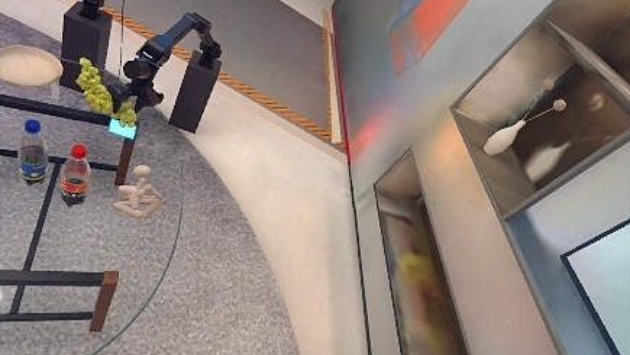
Q1. Need the closer of the clear bottle @ column 70, row 181 and the cream plate @ column 34, row 68 to the camera.
A1. the clear bottle

Q2. Range to point column 219, row 64?
A2. approximately 1.77 m

Q3. Report the depth value at the beige figure ornament @ column 135, row 202.
A3. approximately 1.00 m

Q4. What's the depth to point column 190, row 39?
A4. approximately 2.44 m

Q5. Who is nearer to the camera, point column 215, row 32 or point column 152, row 309?
A5. point column 152, row 309

Q6. what depth is point column 372, row 200 at
A6. approximately 1.99 m

Q7. Point column 601, row 170 further away than point column 177, row 58?
A7. nope

Q8. how far is it the cream plate @ column 34, row 68 to point column 372, row 200
A8. approximately 1.54 m

